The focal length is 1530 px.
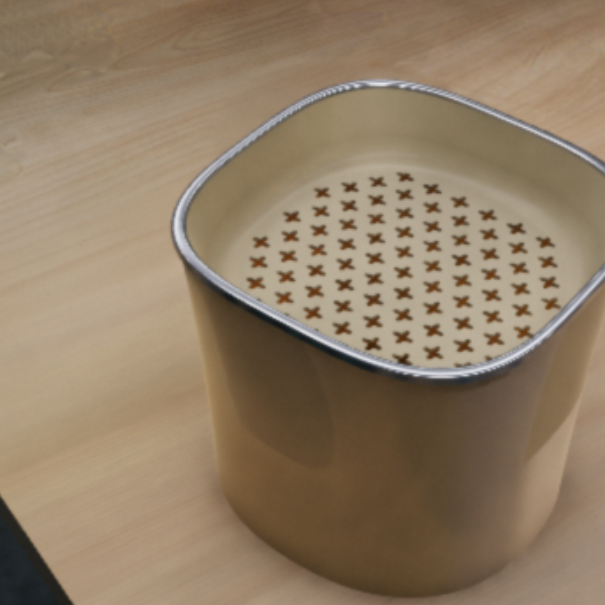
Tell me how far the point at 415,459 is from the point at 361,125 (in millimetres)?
150

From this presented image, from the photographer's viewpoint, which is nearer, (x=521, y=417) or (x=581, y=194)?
(x=521, y=417)

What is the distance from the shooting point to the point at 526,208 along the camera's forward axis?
575mm

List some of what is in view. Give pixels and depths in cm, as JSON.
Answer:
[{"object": "beige strainer bucket", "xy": [442, 510], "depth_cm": 52.6}]

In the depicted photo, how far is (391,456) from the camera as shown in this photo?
0.505m

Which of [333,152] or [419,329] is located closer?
[419,329]

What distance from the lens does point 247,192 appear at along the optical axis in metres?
0.564

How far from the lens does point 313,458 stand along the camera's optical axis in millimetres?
526

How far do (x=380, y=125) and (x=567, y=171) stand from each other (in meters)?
0.077

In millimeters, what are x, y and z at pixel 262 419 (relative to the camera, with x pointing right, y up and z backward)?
(-14, -41, -532)

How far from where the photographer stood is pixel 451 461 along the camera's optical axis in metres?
0.505

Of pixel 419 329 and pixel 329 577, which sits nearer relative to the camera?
pixel 419 329

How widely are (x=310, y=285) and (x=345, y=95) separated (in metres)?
0.086

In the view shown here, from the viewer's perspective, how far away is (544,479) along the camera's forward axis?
1.846 ft

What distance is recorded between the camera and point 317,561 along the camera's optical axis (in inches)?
22.27

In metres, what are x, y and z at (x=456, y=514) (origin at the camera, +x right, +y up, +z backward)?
(0.054, -0.074, -0.530)

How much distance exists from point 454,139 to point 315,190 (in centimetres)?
5.9

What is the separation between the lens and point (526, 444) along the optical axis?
526 millimetres
